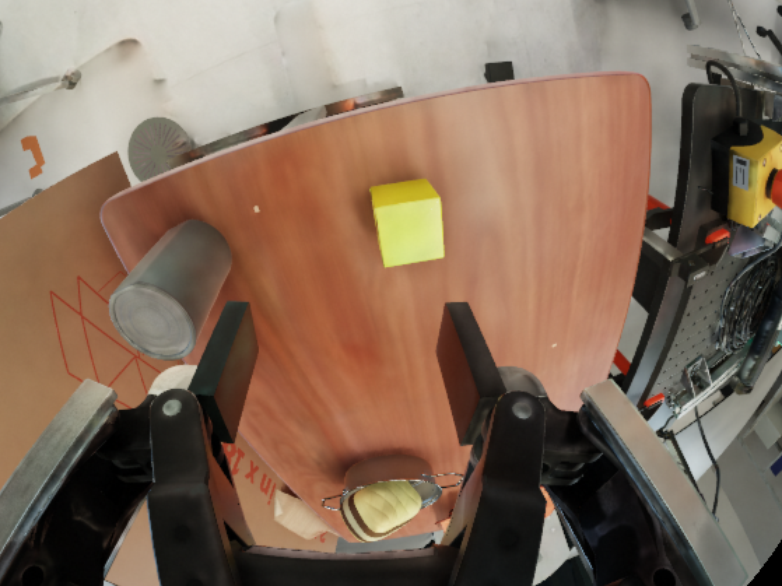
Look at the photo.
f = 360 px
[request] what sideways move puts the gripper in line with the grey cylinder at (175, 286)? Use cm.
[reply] 7.0 left
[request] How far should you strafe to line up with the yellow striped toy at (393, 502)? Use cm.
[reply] 3.9 right
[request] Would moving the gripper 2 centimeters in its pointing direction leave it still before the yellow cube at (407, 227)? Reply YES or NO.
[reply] YES.
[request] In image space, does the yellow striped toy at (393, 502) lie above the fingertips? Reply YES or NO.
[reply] NO.
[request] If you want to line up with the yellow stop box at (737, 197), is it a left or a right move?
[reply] right
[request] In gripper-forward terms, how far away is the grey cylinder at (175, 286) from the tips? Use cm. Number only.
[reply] 2.1
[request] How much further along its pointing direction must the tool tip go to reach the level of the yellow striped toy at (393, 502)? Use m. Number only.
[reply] 0.034
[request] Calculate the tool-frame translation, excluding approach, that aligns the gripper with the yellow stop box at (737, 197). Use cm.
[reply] 35.8 right / 2.8 up
